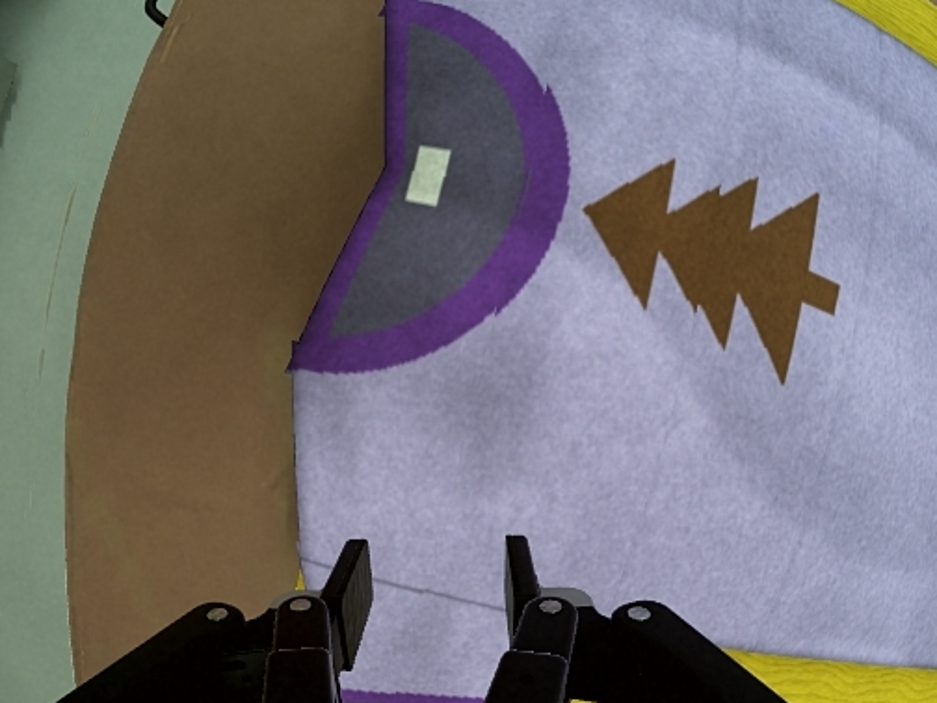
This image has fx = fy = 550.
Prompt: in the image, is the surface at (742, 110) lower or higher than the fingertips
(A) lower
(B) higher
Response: B

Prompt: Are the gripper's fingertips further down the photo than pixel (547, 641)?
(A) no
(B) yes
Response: A

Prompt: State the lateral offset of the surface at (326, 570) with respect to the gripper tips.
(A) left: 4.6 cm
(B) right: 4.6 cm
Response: A

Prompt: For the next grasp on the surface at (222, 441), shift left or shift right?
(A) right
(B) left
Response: B

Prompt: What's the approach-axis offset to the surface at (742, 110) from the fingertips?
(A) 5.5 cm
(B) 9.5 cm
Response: A

